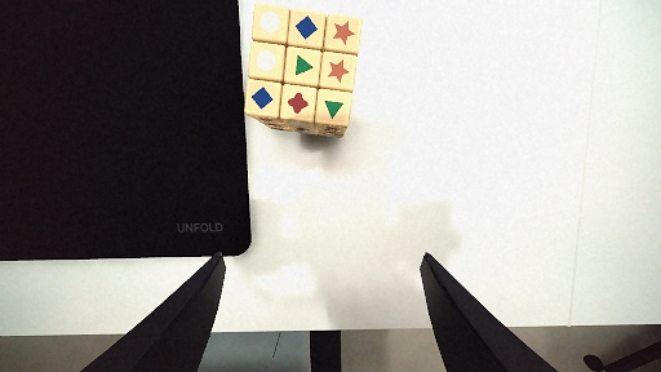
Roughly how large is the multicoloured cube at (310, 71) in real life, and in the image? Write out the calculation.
Physical size ≈ 5.6 cm
Opposite edges: (249, 63), (354, 78)
Size in pixels = √((354 − 249)² + (78 − 63)²) = 106 px
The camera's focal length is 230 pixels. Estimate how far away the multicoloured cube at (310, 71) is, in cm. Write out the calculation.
Depth = focal length × physical size / size in pixels = 230 × 5.6 / 106 = 12.2 cm
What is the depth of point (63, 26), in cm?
17.0
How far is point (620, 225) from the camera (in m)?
0.193
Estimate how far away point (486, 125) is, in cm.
18.4
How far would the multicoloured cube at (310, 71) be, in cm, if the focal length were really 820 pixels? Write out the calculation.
Depth = focal length × physical size / size in pixels = 820 × 5.6 / 106 = 43.3 cm
